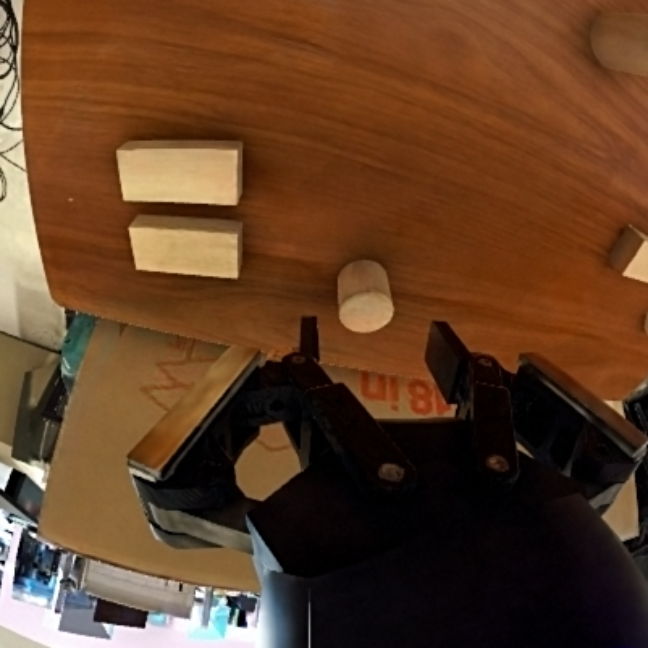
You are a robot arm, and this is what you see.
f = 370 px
The estimated distance from point (563,576) to the wooden block seen at (210,164) is 17.5 cm.
From where the picture was taken, the tall wooden cylinder seen at (621,33) is about 9.1 cm away.
The range from the camera to the short wooden cylinder seen at (369,288) is 18.7 cm.
Comparing the wooden block seen at (210,164) with point (608,498), the nearer to the camera is point (608,498).
The Euclidean distance from the tall wooden cylinder seen at (621,33) to the short wooden cylinder seen at (369,288) measures 18.5 cm.
In this image, the depth of point (563,576) is roughly 3.1 cm.
In camera coordinates, point (5,42) has a depth of 52.1 cm.
